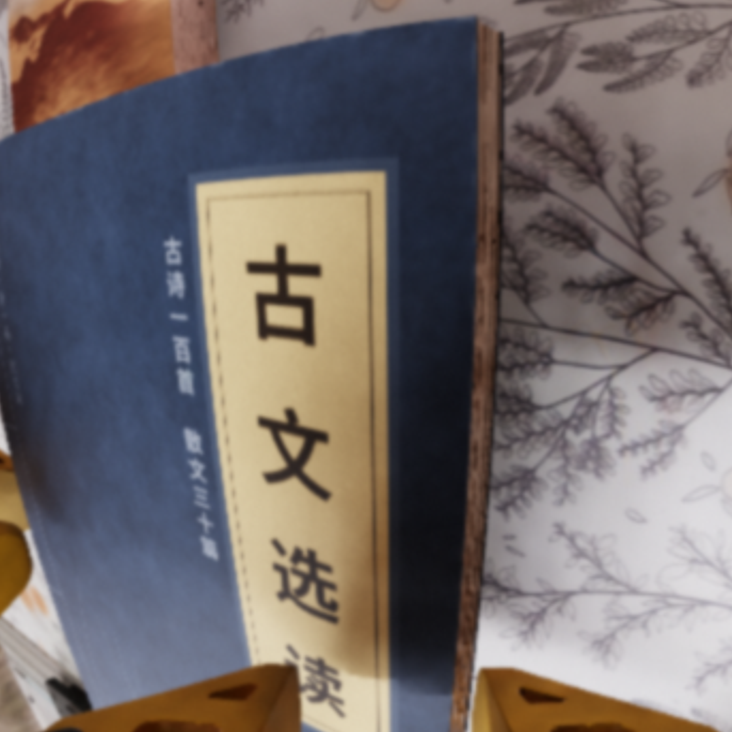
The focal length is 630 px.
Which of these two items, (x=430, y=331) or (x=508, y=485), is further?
(x=508, y=485)

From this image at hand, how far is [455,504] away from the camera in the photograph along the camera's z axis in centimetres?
7.2

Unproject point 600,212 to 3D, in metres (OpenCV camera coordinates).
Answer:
(0.052, -0.035, 0.131)

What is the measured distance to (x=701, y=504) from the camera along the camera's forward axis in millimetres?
131

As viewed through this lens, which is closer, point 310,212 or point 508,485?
point 310,212

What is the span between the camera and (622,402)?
139 mm

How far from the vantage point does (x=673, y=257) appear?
4.87 inches

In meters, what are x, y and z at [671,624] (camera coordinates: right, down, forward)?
(0.080, 0.066, 0.141)

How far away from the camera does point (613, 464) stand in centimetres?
14.3

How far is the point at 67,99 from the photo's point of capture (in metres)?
0.21

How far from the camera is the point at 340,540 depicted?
0.275ft

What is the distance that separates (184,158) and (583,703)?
0.294ft

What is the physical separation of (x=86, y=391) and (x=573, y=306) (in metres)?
0.11

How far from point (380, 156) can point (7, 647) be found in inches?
30.71

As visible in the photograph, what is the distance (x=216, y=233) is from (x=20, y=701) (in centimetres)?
84.6

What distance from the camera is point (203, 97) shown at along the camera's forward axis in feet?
0.26

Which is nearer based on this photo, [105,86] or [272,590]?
[272,590]
